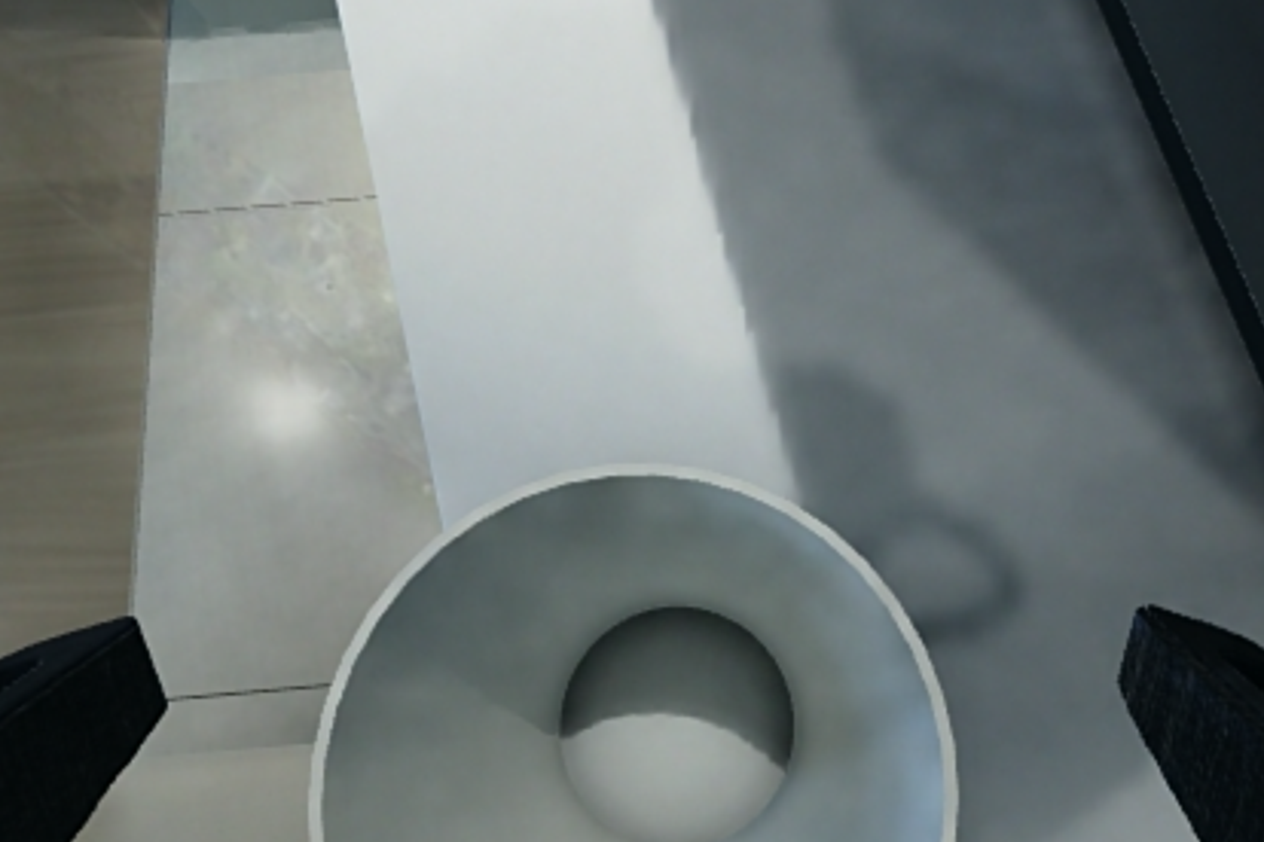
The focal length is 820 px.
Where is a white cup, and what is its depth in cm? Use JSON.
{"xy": [728, 767], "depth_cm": 18.1}
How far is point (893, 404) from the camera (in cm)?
20.2
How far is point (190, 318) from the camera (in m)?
1.014
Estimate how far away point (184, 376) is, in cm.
99.9
